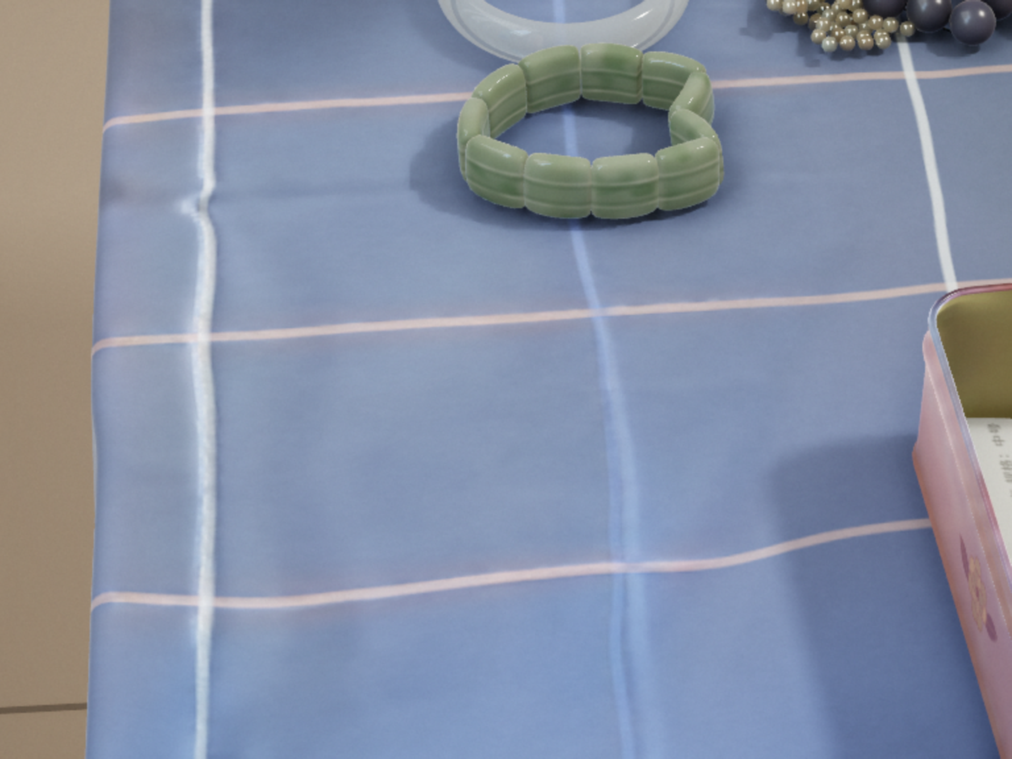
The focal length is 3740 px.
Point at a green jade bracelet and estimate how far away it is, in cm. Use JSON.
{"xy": [505, 170], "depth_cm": 102.2}
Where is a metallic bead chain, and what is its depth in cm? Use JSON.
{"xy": [838, 11], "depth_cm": 108.7}
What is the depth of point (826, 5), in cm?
109.0
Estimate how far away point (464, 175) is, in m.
1.037
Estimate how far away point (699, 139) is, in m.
1.024
